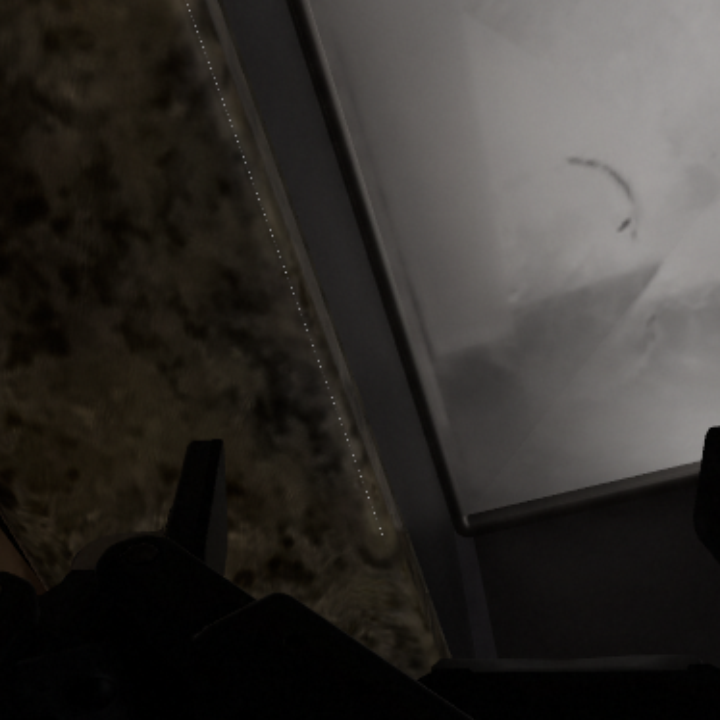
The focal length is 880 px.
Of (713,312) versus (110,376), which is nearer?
(110,376)

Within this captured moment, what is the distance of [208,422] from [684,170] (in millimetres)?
220

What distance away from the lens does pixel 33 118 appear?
0.528ft

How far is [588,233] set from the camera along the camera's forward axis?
341 mm

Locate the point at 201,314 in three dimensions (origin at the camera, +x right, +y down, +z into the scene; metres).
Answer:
(-0.033, -0.009, 0.181)

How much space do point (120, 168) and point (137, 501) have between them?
0.265 ft

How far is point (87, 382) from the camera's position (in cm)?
18.9

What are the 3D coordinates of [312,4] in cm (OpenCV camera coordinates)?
(-1.6, -12.0, 29.6)

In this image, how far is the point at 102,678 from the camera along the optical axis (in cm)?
10.6

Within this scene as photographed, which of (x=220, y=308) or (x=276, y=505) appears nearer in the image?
(x=220, y=308)

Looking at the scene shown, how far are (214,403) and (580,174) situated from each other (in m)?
0.194

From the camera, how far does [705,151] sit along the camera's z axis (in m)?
0.328

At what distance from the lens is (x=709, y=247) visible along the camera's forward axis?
346 mm

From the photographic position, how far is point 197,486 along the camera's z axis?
135 mm

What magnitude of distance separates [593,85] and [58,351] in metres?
0.217

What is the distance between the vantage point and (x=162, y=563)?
10.8 centimetres

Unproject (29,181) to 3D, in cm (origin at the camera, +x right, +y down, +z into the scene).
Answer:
(-6.5, -3.5, 16.7)

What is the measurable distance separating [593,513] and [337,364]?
23.2 centimetres

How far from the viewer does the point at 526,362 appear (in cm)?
36.7

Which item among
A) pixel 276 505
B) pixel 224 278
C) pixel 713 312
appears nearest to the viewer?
pixel 224 278

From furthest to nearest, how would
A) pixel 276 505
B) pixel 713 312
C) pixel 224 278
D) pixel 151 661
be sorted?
pixel 713 312 → pixel 276 505 → pixel 224 278 → pixel 151 661

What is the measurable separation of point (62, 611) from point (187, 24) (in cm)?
10.2

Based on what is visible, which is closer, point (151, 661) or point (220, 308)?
point (151, 661)
